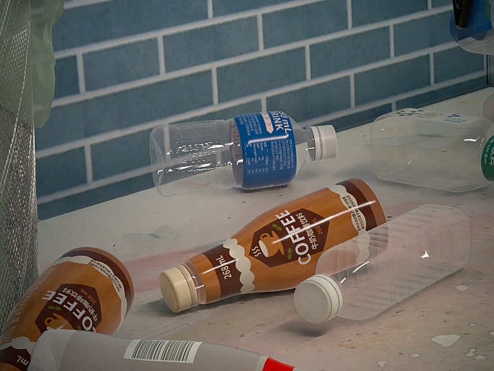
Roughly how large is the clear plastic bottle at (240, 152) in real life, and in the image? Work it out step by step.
True size ≈ 14.2 cm
Edge pixels: (151, 163), (314, 143)
Size in the image = √((314 − 151)² + (163 − 143)²) = 164 px
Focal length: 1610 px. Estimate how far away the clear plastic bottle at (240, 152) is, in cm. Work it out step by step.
Distance from the camera = focal length × true size / size in the image = 1610 × 14.2 / 164 = 139.4 cm
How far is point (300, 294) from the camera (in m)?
1.03
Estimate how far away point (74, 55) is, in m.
1.39
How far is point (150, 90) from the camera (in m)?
1.46
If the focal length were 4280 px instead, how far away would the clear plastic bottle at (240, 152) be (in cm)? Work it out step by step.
Distance from the camera = focal length × true size / size in the image = 4280 × 14.2 / 164 = 370.6 cm
